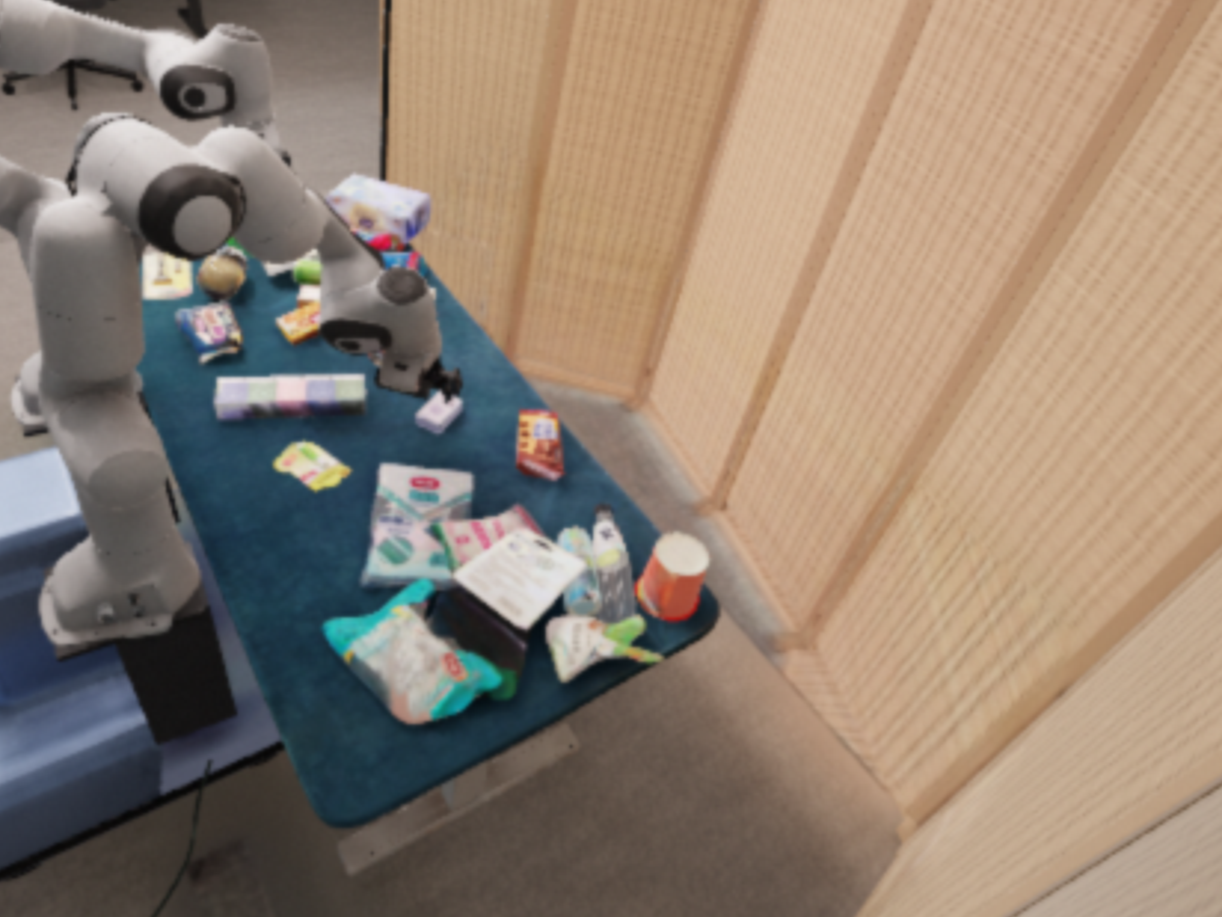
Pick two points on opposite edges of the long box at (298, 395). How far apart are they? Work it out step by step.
Actual size ≈ 27.8 cm
Edges: (214, 398), (364, 394)
Size in pixels = √((364 − 214)² + (398 − 394)²) = 150 px
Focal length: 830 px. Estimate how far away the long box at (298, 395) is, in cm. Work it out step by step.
Distance = focal length × actual size ÷ size in pixels = 830 × 27.8 ÷ 150 = 153.8 cm
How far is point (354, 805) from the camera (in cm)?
108.2
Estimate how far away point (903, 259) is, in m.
1.735
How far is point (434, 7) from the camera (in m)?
2.366
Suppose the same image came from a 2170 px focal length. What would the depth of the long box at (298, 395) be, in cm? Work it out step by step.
Distance = focal length × actual size ÷ size in pixels = 2170 × 27.8 ÷ 150 = 402.2 cm
